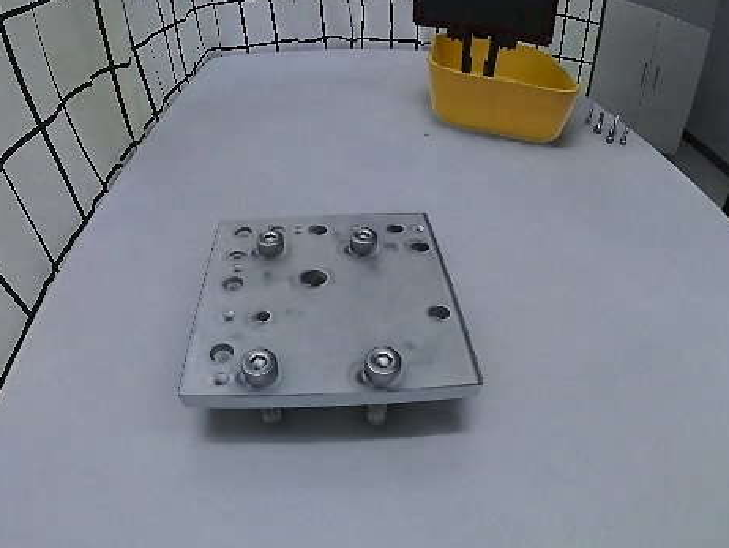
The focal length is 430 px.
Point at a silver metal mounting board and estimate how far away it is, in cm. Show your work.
Location: (303, 280)
Edges: (194, 321), (463, 317)
Apparent size = sqrt((463 - 194)**2 + (321 - 317)**2) = 269 px
Actual size ~ 11.6 cm
Depth = focal length * actual size / apparent size = 430 * 11.6 / 269 = 18.5 cm
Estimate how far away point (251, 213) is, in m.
0.30
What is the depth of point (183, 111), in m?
0.48
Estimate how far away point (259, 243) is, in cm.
20.7
